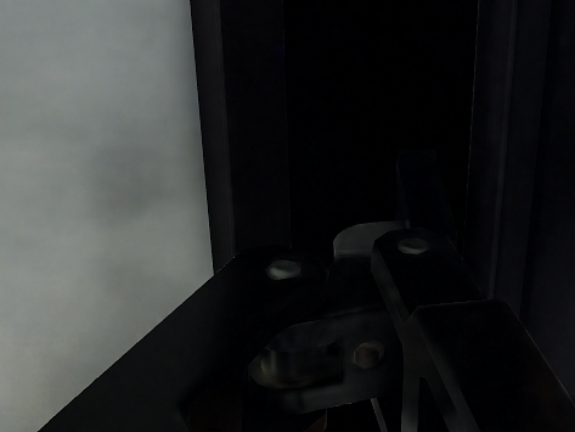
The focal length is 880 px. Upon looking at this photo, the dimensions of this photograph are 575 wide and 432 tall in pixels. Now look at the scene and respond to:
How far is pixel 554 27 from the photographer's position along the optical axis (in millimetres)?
154

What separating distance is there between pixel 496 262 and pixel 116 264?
0.232 ft

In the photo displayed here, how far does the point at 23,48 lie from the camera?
4.65 inches

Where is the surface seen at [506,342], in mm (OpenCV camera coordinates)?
(24, 14, 96)

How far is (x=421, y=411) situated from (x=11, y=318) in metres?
0.061

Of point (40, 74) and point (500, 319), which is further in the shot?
point (40, 74)

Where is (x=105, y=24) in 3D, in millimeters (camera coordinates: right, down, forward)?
(-26, -27, 128)

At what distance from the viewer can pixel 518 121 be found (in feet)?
0.508

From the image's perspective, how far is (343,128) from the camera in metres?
0.584

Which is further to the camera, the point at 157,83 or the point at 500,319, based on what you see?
the point at 157,83

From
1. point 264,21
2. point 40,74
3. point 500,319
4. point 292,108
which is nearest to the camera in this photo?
point 500,319

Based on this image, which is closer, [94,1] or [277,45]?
[94,1]

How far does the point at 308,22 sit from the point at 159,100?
444 mm

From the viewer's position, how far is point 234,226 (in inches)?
6.06

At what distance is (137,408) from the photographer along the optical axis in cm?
9.5

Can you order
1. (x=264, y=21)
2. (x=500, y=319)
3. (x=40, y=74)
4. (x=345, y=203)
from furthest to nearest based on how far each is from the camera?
(x=345, y=203)
(x=264, y=21)
(x=40, y=74)
(x=500, y=319)

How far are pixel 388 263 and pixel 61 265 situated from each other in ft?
0.162

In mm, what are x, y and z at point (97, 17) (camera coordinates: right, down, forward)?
(-27, -28, 126)

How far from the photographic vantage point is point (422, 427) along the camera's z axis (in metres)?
0.105

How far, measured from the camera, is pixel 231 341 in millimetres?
105

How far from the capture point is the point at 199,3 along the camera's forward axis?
138 mm

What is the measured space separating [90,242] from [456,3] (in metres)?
0.400

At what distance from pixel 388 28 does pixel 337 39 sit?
0.134 ft
